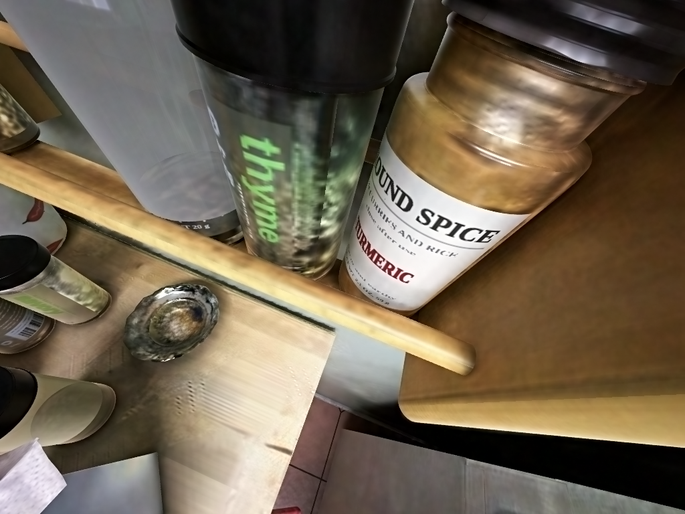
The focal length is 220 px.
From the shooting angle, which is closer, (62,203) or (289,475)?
(62,203)

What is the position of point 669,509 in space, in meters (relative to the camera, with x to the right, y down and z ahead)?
(0.190, 0.146, 0.129)

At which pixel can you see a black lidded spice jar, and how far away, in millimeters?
[74, 290], 229 millimeters

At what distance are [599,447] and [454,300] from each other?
1.575 feet

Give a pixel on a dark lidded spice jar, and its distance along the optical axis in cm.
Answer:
(61, 399), 17.2 cm

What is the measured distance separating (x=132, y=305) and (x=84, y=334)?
49 mm

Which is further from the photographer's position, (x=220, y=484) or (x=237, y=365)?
(x=237, y=365)

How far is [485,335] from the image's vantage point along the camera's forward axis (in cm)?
6.4

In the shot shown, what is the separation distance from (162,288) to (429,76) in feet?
1.109

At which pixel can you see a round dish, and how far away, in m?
(182, 327), 0.276 m

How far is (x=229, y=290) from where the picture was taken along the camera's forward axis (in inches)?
12.43

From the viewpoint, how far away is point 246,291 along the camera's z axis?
1.077 ft

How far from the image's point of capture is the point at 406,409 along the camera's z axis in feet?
0.313

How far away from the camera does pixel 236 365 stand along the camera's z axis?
10.45 inches

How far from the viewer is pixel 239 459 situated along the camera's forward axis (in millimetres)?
220

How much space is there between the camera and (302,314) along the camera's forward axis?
0.326 m

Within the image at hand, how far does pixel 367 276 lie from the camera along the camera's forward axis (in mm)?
87

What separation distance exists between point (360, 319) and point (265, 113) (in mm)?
56

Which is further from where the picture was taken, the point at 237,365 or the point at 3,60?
the point at 237,365

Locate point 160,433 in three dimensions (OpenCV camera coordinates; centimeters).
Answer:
(-18.0, 17.4, 22.0)
